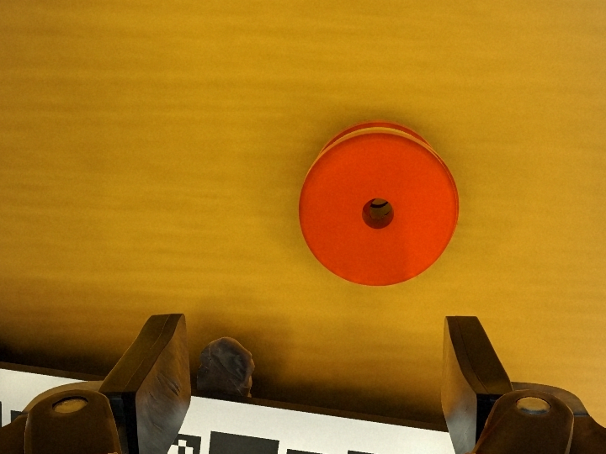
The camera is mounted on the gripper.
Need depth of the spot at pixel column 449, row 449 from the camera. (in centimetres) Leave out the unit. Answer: 20.2
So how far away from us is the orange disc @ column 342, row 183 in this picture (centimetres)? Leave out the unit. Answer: 16.5
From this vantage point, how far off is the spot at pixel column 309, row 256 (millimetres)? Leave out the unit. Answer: 211
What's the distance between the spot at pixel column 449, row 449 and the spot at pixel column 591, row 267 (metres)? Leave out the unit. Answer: 0.068
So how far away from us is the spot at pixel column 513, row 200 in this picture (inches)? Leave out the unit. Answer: 8.0
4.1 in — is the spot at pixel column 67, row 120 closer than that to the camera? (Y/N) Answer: N.
